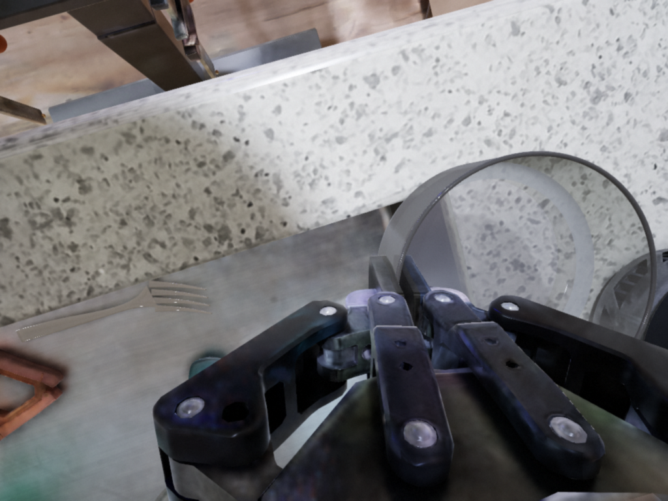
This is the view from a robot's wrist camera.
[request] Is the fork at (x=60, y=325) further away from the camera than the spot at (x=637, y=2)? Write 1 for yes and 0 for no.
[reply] 1
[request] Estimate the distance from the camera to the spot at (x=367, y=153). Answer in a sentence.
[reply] By my estimate, the spot at (x=367, y=153) is 0.227 m from the camera.
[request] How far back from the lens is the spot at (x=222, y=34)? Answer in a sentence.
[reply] From where the picture was taken, the spot at (x=222, y=34) is about 0.994 m away.
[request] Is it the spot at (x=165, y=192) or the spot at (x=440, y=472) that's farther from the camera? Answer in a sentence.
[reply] Of the two, the spot at (x=165, y=192) and the spot at (x=440, y=472), the farther is the spot at (x=165, y=192).
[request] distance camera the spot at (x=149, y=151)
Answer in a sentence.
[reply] The spot at (x=149, y=151) lies at roughly 0.213 m from the camera.
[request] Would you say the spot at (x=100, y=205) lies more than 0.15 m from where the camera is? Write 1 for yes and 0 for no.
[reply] 1
